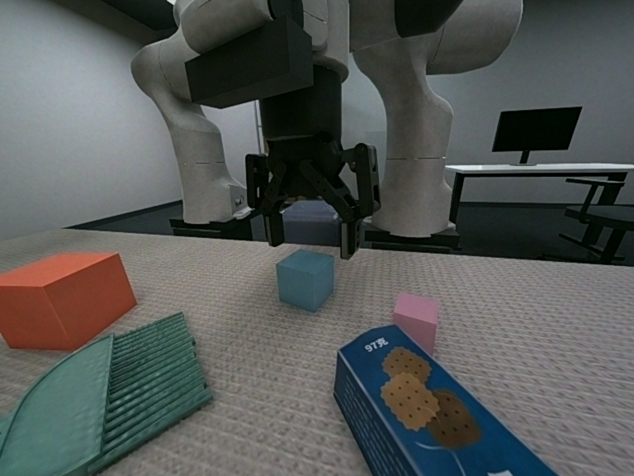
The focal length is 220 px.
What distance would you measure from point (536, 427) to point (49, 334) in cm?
38.9

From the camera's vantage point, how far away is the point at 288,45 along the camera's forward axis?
11.6cm

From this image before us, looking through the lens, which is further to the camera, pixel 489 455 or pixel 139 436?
pixel 139 436

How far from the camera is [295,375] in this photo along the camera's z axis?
0.585 feet

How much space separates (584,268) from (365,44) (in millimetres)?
434

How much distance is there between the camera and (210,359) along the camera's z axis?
0.640 ft

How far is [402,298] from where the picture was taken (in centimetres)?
21.3

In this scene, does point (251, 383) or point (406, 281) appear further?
point (406, 281)

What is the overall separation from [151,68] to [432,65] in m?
0.543

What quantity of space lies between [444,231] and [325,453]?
40.6cm

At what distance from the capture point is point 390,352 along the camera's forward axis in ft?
0.480

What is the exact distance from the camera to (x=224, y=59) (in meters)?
0.138

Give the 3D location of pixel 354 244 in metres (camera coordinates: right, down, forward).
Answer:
(0.035, 0.006, 0.209)

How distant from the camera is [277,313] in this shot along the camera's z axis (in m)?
0.249

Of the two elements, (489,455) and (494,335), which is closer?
(489,455)

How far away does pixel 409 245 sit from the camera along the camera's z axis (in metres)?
0.425

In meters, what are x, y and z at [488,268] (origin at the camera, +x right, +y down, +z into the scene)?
(0.256, 0.046, 0.330)

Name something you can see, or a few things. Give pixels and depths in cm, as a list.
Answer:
- green hand brush [64,430]: 13.9 cm
- orange cube [76,308]: 20.7 cm
- blue cube [308,290]: 24.2 cm
